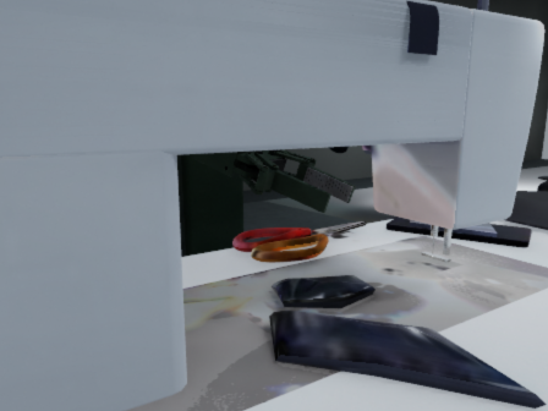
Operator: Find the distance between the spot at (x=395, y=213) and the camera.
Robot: Close to 407 mm.
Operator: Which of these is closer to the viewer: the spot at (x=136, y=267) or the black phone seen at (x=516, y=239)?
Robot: Looks like the spot at (x=136, y=267).
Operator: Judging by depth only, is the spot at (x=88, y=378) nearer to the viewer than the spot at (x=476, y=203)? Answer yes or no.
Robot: yes
